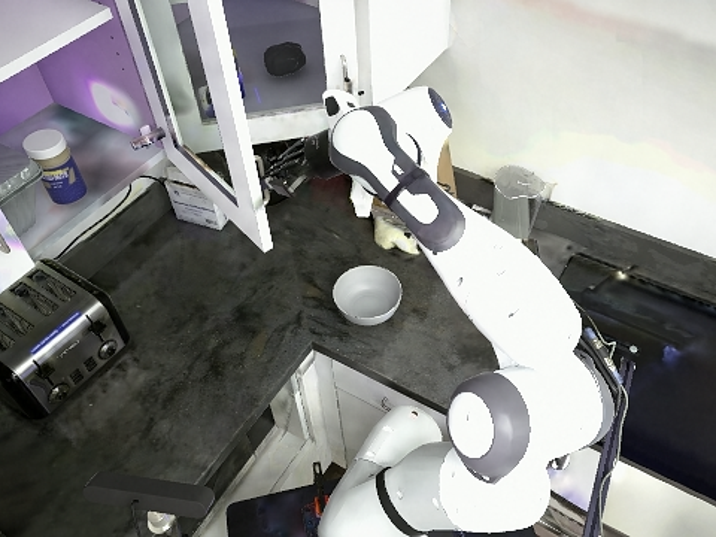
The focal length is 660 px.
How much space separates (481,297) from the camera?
0.74m

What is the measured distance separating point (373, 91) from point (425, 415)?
2.346ft

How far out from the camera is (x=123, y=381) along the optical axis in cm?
157.2

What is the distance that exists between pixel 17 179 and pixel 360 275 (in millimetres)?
825

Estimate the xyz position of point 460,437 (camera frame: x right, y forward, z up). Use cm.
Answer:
(10.8, 69.3, -17.9)

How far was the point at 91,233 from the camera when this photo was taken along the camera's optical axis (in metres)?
1.76

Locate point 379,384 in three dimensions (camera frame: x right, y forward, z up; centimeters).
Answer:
(5.4, 162.5, -28.5)

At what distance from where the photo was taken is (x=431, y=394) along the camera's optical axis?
1504 mm

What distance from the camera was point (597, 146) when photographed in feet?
5.19

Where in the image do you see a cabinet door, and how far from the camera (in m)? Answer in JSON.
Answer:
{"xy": [191, 30], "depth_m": 0.963}

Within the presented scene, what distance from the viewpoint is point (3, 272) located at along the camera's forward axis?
114.4 cm

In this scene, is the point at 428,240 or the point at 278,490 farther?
the point at 278,490

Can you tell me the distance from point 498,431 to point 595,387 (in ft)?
0.53

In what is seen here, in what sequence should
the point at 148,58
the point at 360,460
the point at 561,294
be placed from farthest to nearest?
the point at 148,58 > the point at 360,460 > the point at 561,294

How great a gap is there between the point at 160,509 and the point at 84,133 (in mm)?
864

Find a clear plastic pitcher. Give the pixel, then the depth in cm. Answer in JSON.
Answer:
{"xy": [513, 175], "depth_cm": 171.8}

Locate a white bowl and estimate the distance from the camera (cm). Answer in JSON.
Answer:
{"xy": [364, 287], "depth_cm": 171.0}

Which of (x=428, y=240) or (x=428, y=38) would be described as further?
(x=428, y=38)

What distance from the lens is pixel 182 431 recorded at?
1.48 m

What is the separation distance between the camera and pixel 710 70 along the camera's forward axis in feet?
4.32
